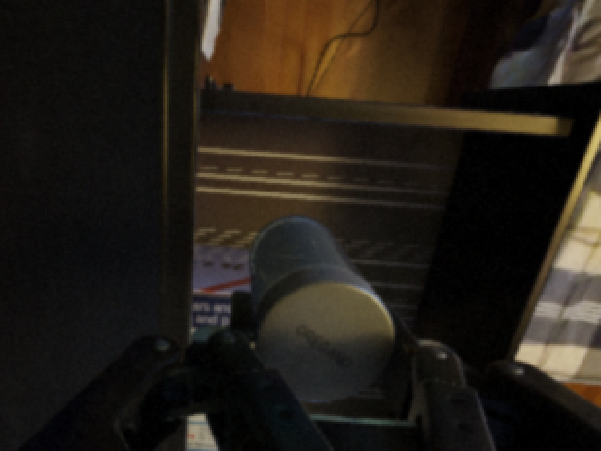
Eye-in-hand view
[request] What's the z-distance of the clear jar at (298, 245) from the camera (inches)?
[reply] 6.6 inches from the camera.
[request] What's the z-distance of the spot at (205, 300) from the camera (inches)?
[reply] 13.3 inches from the camera.
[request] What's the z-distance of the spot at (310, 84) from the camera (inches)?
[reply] 55.9 inches from the camera.
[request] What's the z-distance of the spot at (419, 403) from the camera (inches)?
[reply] 4.1 inches from the camera.
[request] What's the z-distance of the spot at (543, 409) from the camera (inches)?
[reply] 4.4 inches from the camera.
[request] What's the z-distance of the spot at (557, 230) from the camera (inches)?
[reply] 13.2 inches from the camera.
